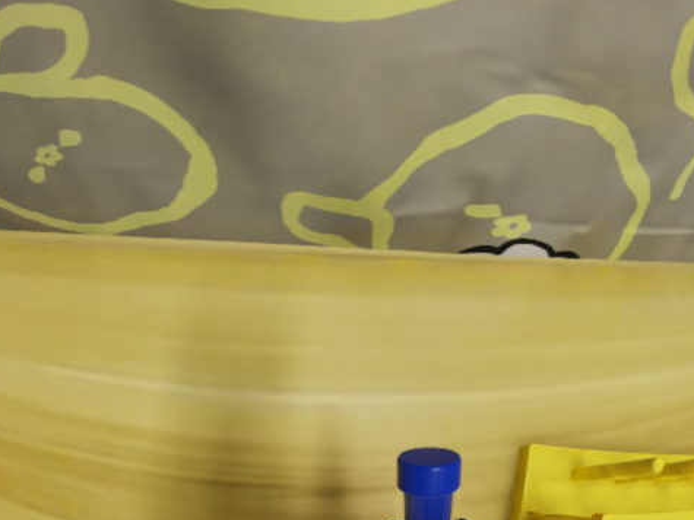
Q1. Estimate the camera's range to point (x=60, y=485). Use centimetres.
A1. approx. 17.8 cm

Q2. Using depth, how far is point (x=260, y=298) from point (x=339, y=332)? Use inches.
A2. approx. 2.0 in

